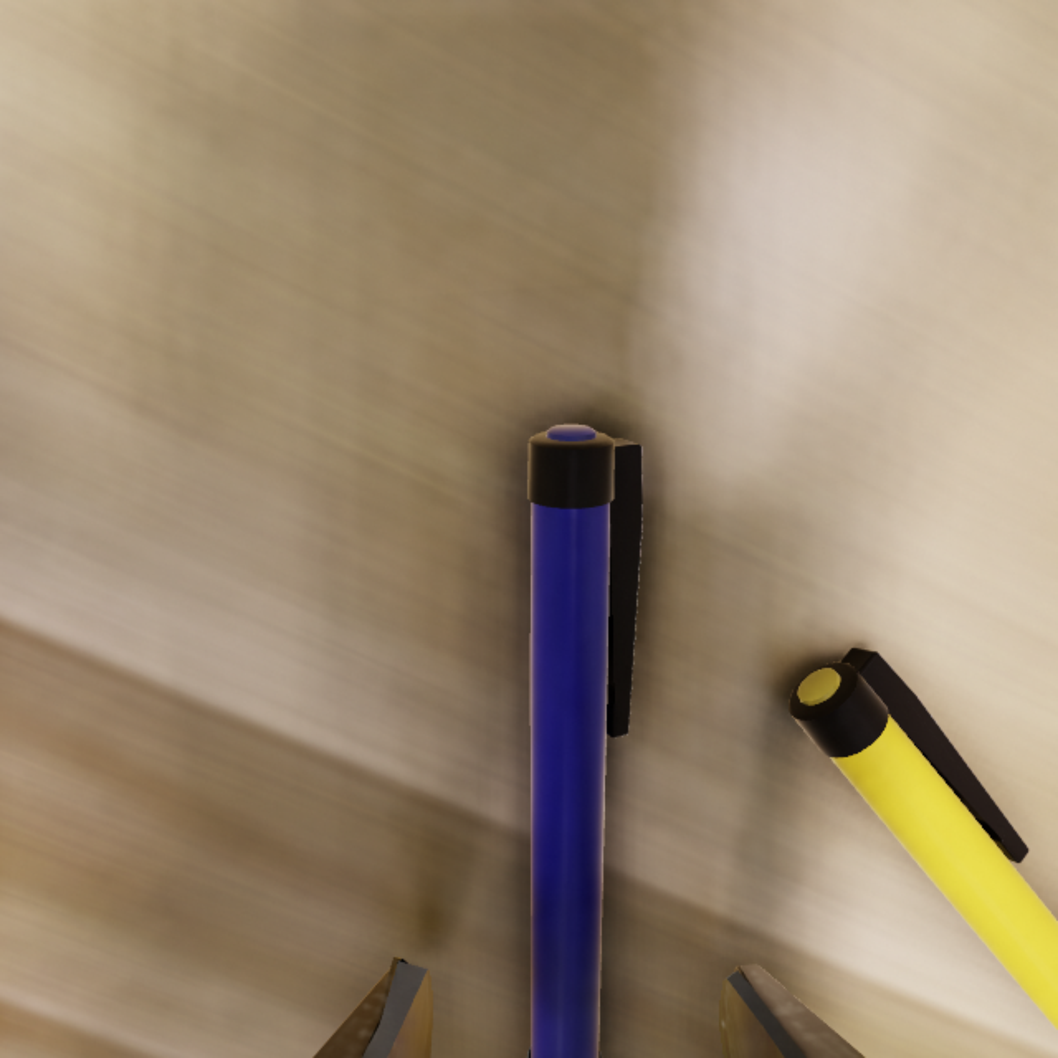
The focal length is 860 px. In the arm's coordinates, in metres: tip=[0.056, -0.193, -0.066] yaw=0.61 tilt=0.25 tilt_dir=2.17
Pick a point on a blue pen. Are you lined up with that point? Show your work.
Blue pen: at (566, 688)
Where the gripper would land: (568, 907)
Offset right in the picture ≈ -0.001 m
Offset up in the picture ≈ 0.040 m
Picture right, in the arm's axes = (cos(yaw), sin(yaw)) = (cos(0.61), sin(0.61)) = (0.820, 0.573)
Picture up, in the arm's axes = (-sin(yaw), cos(yaw)) = (-0.573, 0.820)
Move = offset right · picture right + offset up · picture up = -0.001 · (0.820, 0.573) + 0.040 · (-0.573, 0.820) = (-0.024, 0.032) m
Goal = tip + move = (0.056, -0.193) + (-0.024, 0.032) = (0.032, -0.161) m
Length of the move = √((-0.024)² + 0.032²) = 0.040 m
Lined up (within 0.02 m)? 0.040 ≥ 0.02, so no
